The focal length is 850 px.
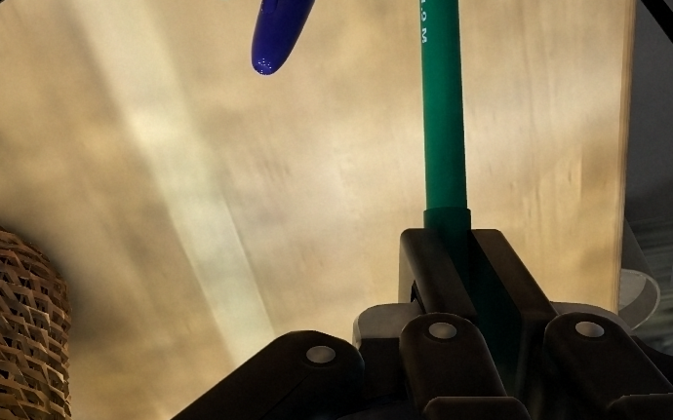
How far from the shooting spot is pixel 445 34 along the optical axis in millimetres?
173

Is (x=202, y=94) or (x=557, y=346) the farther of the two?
(x=202, y=94)

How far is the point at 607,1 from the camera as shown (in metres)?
0.322

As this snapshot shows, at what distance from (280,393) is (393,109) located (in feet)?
0.826

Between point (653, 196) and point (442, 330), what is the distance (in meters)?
1.684

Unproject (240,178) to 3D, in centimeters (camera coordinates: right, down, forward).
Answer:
(-4.2, -1.4, 36.6)

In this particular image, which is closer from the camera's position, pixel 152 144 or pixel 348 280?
pixel 152 144

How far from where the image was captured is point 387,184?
0.375m

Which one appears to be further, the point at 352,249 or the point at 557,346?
the point at 352,249

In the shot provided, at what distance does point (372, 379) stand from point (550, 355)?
0.026 metres

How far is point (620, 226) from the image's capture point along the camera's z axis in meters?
0.406

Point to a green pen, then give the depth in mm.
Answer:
(439, 173), 167 mm

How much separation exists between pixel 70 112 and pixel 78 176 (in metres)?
0.034

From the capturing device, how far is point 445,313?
0.126m

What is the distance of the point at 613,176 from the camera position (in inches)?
15.07

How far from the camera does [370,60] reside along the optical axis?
1.087 feet

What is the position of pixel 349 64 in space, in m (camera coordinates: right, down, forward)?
(0.005, -0.057, 0.332)

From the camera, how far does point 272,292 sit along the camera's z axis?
416 millimetres
